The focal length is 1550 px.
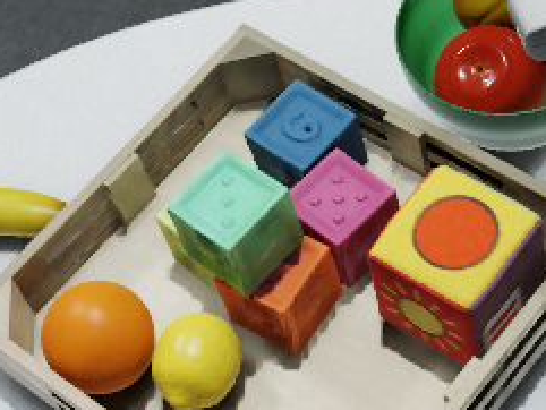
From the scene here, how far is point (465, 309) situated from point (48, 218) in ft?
1.02

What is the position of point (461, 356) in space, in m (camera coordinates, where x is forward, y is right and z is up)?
(0.935, 0.114, -0.092)

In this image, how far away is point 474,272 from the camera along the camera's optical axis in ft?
2.93

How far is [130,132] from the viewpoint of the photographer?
111.0 centimetres

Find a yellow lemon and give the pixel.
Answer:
(195, 343)

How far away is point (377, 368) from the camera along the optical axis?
0.96 m

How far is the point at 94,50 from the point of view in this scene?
116.1 cm

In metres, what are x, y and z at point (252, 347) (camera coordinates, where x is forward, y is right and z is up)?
(0.986, -0.013, -0.090)

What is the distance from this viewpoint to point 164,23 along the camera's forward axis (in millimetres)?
1163

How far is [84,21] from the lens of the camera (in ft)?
7.24

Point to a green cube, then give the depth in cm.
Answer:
(218, 216), 91.9 cm

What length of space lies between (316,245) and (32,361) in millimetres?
186

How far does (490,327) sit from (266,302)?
0.445ft

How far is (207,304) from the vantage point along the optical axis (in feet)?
3.31

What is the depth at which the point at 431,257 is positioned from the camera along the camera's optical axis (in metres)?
0.90

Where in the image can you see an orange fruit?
(84, 325)

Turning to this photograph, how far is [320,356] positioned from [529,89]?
214 millimetres

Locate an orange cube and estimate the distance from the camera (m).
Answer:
[284,304], 0.936 m
